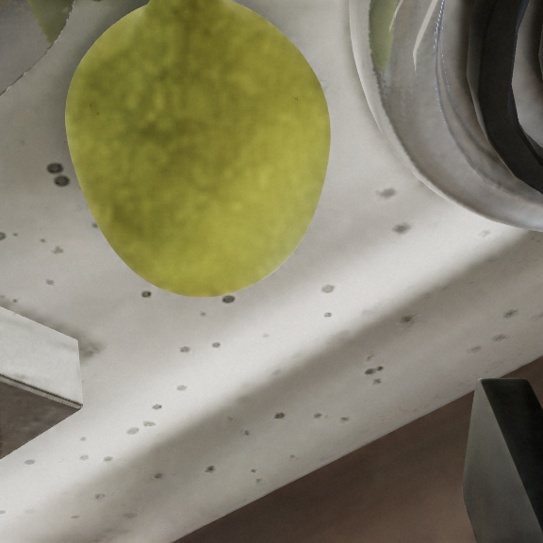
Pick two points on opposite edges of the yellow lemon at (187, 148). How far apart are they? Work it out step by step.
Real size ≈ 3.7 cm
Opposite edges: (69, 148), (329, 148)
Apparent size = 329 - 69 = 260 px
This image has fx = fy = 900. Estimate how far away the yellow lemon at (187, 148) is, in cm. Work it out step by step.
Depth = focal length × real size / apparent size = 900 × 3.7 / 260 = 12.8 cm
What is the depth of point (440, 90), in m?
0.15
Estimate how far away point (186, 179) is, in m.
0.12
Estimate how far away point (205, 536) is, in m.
0.31
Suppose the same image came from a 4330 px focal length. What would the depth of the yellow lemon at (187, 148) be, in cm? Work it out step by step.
Depth = focal length × real size / apparent size = 4330 × 3.7 / 260 = 61.6 cm
